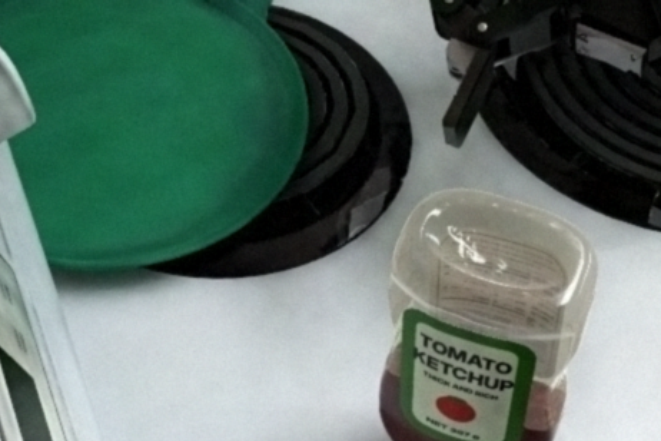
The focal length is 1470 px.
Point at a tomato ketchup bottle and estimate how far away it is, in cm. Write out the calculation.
Pixel: (507, 351)
Endpoints: (390, 317), (567, 365)
Size in the image = √((567 − 390)² + (365 − 317)²) = 183 px
Actual size ≈ 6.8 cm
Distance = focal length × actual size ÷ size in the image = 1470 × 6.8 ÷ 183 = 54.6 cm
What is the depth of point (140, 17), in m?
0.74
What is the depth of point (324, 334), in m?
0.67
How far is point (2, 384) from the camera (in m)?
0.40
